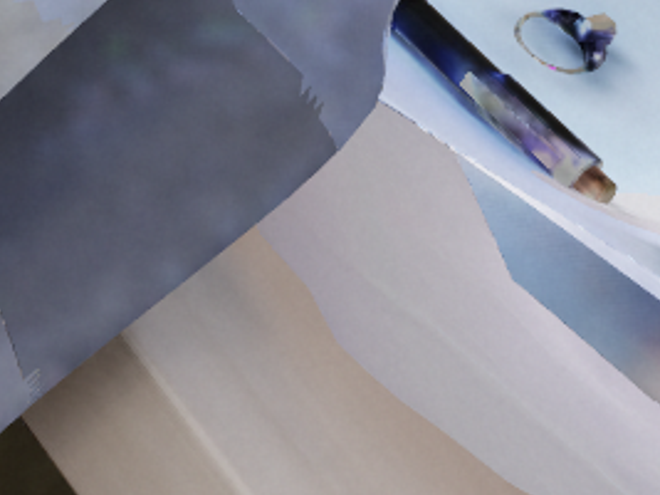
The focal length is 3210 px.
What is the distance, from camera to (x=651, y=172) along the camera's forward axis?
2.481 feet

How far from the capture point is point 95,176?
22.85 inches

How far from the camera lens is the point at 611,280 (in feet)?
2.166

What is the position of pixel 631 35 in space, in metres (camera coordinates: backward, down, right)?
(-0.806, -0.053, 0.076)

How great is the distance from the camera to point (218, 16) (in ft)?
1.895

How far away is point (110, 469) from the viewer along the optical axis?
1.949 ft

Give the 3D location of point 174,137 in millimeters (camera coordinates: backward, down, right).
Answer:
(-577, -20, -28)

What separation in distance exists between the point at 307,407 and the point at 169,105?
0.073 meters

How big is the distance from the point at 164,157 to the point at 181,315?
46 millimetres

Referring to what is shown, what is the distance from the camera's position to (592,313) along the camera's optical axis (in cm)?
63.3

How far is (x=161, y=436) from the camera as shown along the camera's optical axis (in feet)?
1.929

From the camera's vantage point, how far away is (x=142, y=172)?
0.577 metres
